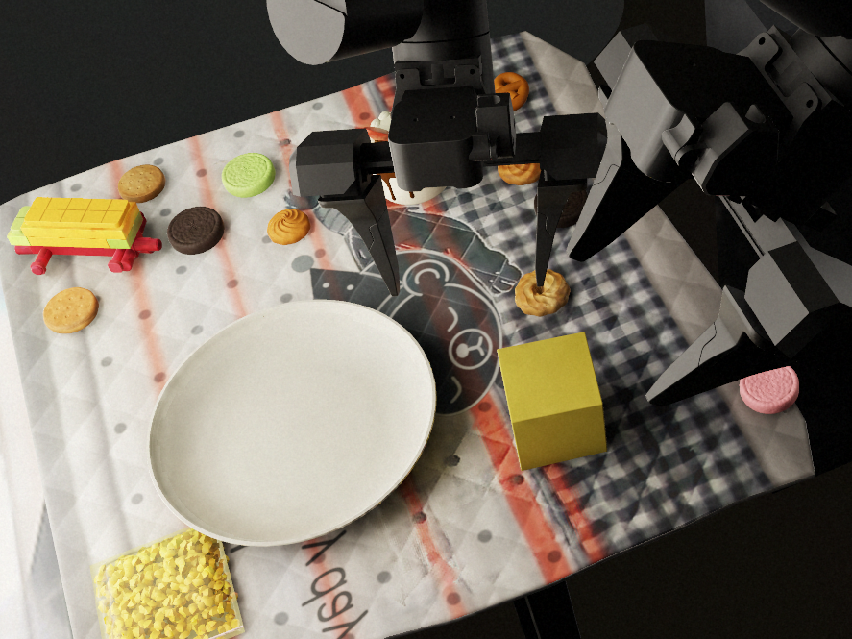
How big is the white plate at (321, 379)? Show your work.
Physical size ≈ 19.6 cm
Opposite edges: (156, 490), (426, 355)
Apparent size = √((426 − 156)² + (490 − 355)²) = 302 px
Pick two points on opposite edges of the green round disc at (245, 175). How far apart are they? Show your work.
Physical size ≈ 4.1 cm
Opposite edges: (224, 186), (271, 163)
Apparent size = √((271 − 224)² + (186 − 163)²) = 52 px
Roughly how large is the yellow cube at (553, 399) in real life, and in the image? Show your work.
Physical size ≈ 8.1 cm
Opposite edges: (542, 340), (566, 460)
Apparent size = √((566 − 542)² + (460 − 340)²) = 122 px
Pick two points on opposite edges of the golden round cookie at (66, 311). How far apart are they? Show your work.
Physical size ≈ 4.0 cm
Opposite edges: (45, 323), (96, 297)
Apparent size = √((96 − 45)² + (323 − 297)²) = 57 px
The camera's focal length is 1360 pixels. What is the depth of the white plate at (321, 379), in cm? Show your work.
Depth = focal length × physical size / apparent size = 1360 × 19.6 / 302 = 88.3 cm
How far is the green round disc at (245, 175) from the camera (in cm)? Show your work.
Depth = focal length × physical size / apparent size = 1360 × 4.1 / 52 = 107.2 cm
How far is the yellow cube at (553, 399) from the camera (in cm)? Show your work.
Depth = focal length × physical size / apparent size = 1360 × 8.1 / 122 = 90.3 cm
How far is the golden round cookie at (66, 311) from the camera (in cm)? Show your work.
Depth = focal length × physical size / apparent size = 1360 × 4.0 / 57 = 95.4 cm
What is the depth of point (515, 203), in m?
1.041
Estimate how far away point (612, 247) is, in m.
1.005
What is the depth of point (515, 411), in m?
0.854
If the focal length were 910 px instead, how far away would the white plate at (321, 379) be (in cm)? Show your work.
Depth = focal length × physical size / apparent size = 910 × 19.6 / 302 = 59.1 cm
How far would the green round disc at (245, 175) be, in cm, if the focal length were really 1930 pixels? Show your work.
Depth = focal length × physical size / apparent size = 1930 × 4.1 / 52 = 152.2 cm
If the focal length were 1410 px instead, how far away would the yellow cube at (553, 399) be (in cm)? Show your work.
Depth = focal length × physical size / apparent size = 1410 × 8.1 / 122 = 93.6 cm
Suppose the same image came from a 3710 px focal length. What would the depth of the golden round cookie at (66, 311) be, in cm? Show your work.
Depth = focal length × physical size / apparent size = 3710 × 4.0 / 57 = 260.4 cm
